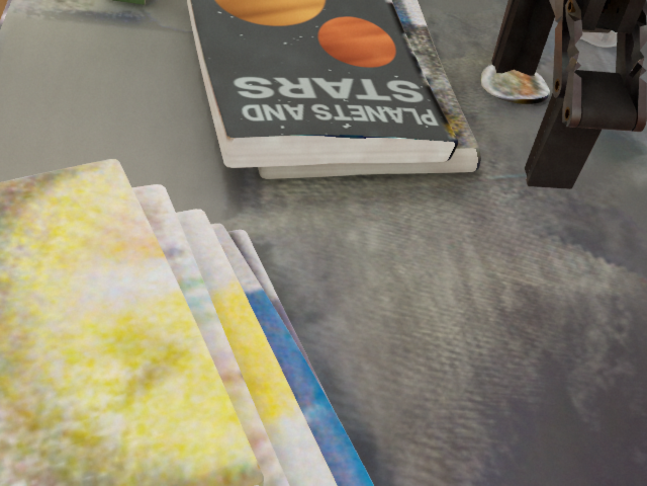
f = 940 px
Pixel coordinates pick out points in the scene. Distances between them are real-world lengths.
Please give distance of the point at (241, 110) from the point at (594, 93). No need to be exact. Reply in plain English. ~29 centimetres
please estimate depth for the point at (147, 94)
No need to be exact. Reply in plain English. About 71 centimetres from the camera.
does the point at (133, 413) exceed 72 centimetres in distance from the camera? no
